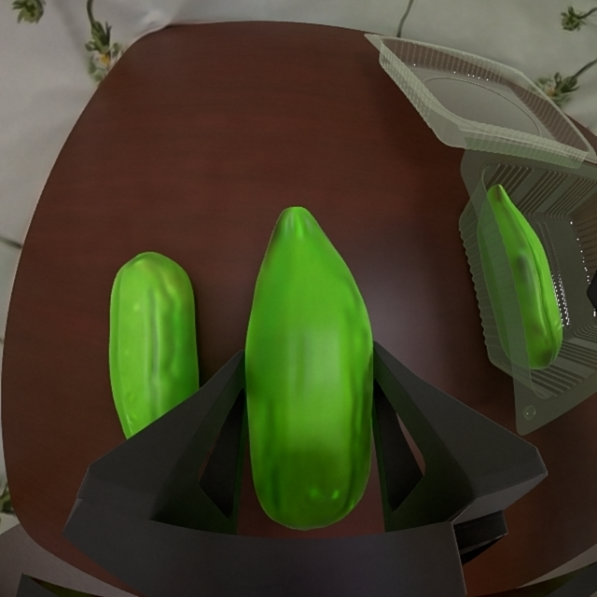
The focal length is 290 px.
(1) What's farther from the viewpoint: the spot at (x=217, y=73) or the spot at (x=457, y=272)?
Solution: the spot at (x=217, y=73)
(2) what is distance of the spot at (x=174, y=102) to the camera
Solution: That's 207mm.
(3) I want to know how far the spot at (x=59, y=161) is from the camera.
Solution: Roughly 195mm from the viewpoint.
(4) So is the spot at (x=201, y=360) further from the camera than 100mm, would you say? Answer yes or no.
Solution: yes
